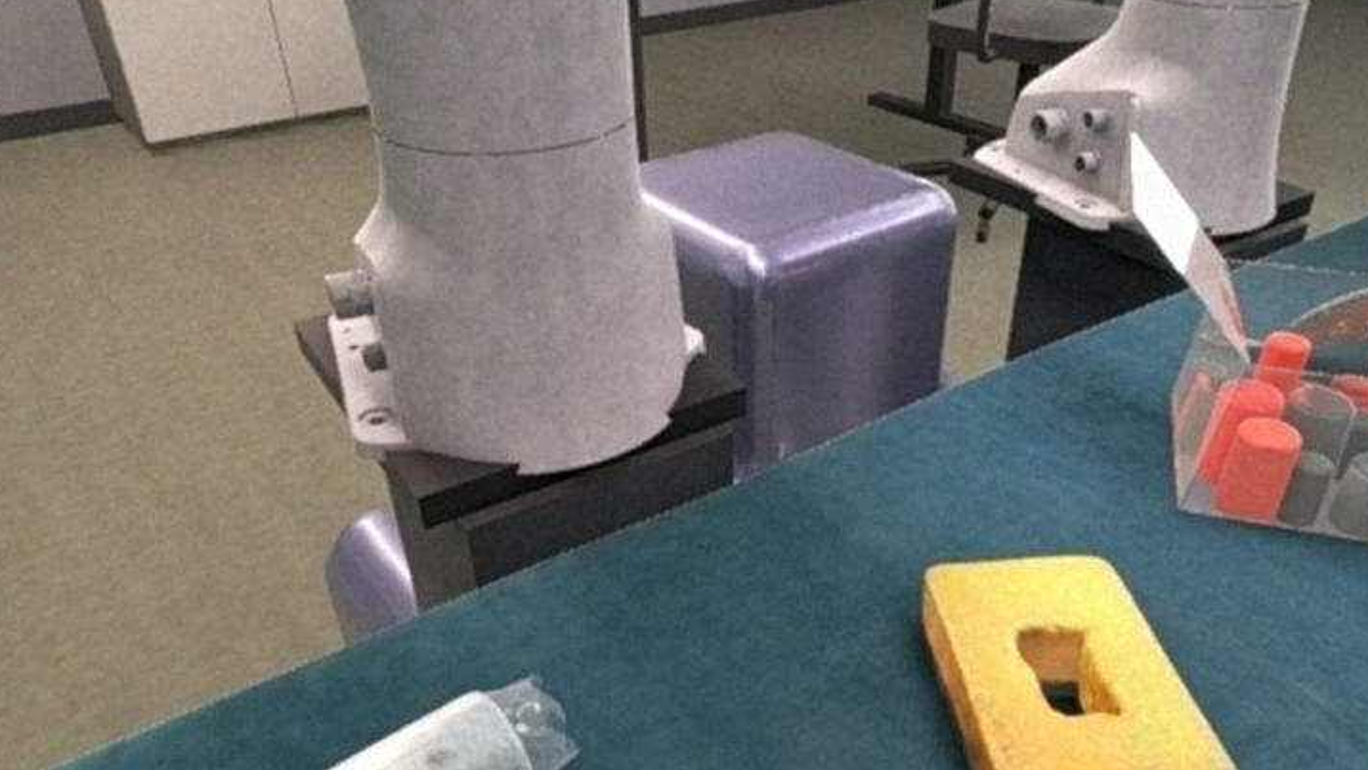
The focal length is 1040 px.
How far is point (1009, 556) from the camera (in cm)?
43.6
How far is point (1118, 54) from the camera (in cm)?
69.7
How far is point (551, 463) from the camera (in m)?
0.469
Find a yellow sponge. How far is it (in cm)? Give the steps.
Location: (1145, 717)
Edges: (961, 744), (1172, 669)
Size in the image = √((1172 − 961)² + (744 − 669)²) = 224 px
Real size ≈ 7.3 cm
Depth = focal length × real size / size in the image = 1040 × 7.3 / 224 = 33.9 cm
